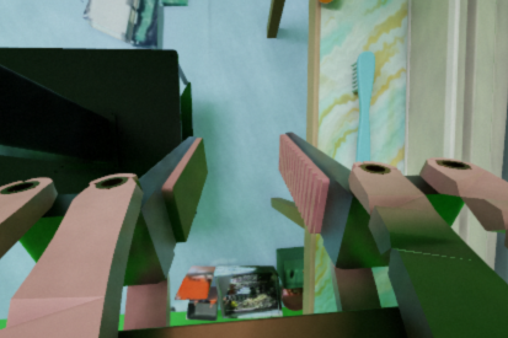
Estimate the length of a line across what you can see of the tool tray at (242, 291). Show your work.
Actual span: about 28.8 cm
Opposite edges: (217, 291), (280, 291)
Apparent span = 280 - 217 = 63 px
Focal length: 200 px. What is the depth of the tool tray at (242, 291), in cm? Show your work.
Distance = focal length * actual span / apparent span = 200 * 28.8 / 63 = 91.4 cm
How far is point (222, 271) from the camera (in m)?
0.926
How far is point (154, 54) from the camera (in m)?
0.636
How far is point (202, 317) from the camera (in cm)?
88.5
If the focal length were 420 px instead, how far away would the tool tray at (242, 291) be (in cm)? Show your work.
Distance = focal length * actual span / apparent span = 420 * 28.8 / 63 = 192.0 cm
